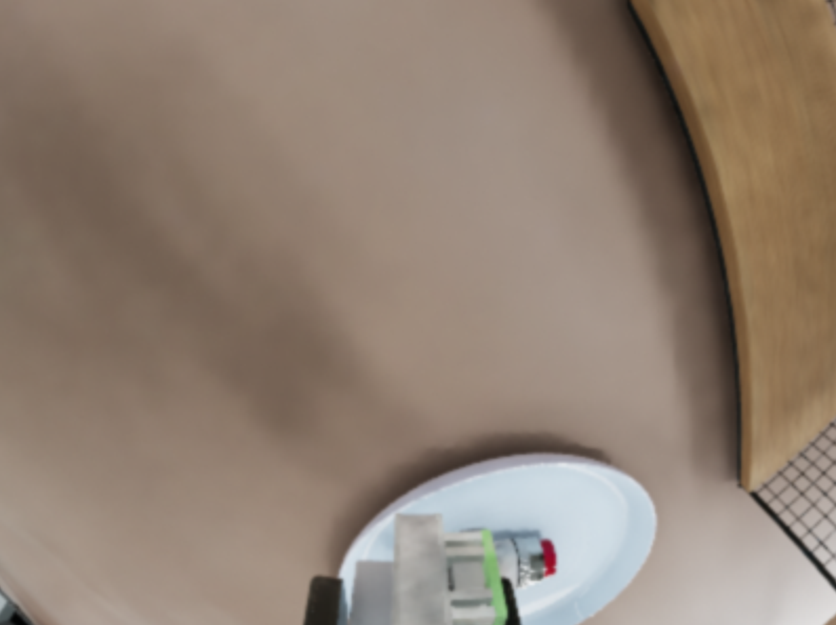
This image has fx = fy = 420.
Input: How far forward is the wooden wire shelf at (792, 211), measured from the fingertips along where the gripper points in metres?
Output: Approximately 0.084 m.
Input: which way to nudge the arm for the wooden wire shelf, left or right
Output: Right.
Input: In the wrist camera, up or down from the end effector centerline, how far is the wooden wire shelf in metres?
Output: 0.097 m up.
